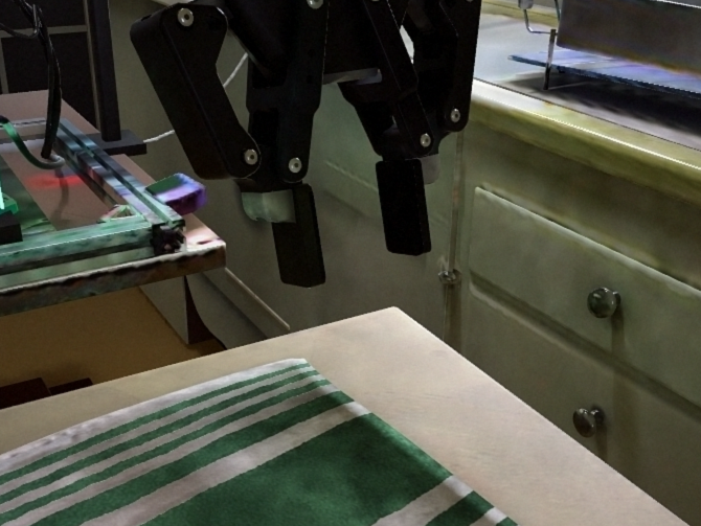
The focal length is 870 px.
What's the depth to the spot at (525, 476)?
A) 35.3 cm
B) 76.4 cm
C) 51.9 cm
D) 112.3 cm
Answer:
A
Who's closer to the camera, the spot at (497, 406) or the kitchen drawer seen at (682, 349)?
A) the kitchen drawer seen at (682, 349)
B) the spot at (497, 406)
Answer:
B
How far from the camera would you say the dish rack seen at (636, 19) is?
A) 45.3 cm
B) 88.3 cm
C) 23.3 cm
D) 11.9 cm
Answer:
B
Is it the spot at (658, 126) or the spot at (271, 106) that's farther from the camera?
A) the spot at (658, 126)
B) the spot at (271, 106)
Answer:
A
The spot at (218, 172) closer than 59 cm to the lens?
A) Yes
B) No
Answer:
A
How far is the kitchen drawer seen at (682, 349) away from the dish rack seen at (636, 19)?
A) 17.1 cm
B) 33.9 cm
C) 12.2 cm
D) 24.1 cm
Answer:
B
Can you tell if the spot at (360, 521) is more than 25 cm away from the camera?
A) No
B) Yes
Answer:
B
